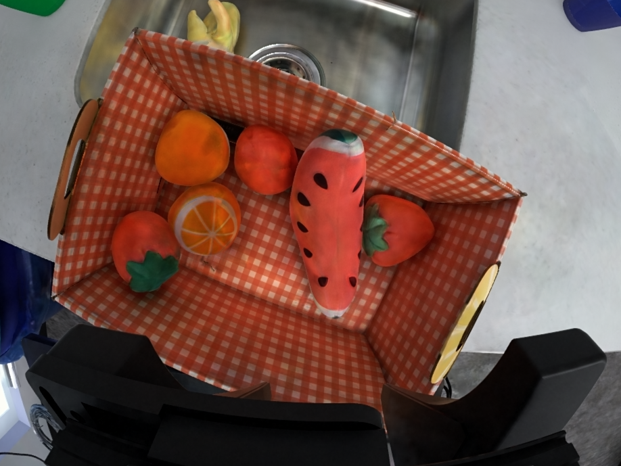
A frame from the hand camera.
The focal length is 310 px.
**Question:** What depth does the camera see the blue cup at (586, 5) at?
**Answer:** 19.0 cm.

**Question:** distance from the red toy watermelon slice at (323, 203) to the red toy strawberry at (139, 255)?
**Answer:** 12.2 cm.

**Question:** Compute the norm of the vector from the orange plush fruit at (191, 138) to pixel (408, 412).
**Answer:** 19.1 cm.

**Question:** Judging by depth only, is pixel (441, 116) nearer to the viewer than the red toy strawberry at (139, 255)?
**Answer:** Nope.

**Question:** What's the camera's distance to the red toy watermelon slice at (323, 203)?
**Answer:** 19.2 cm.

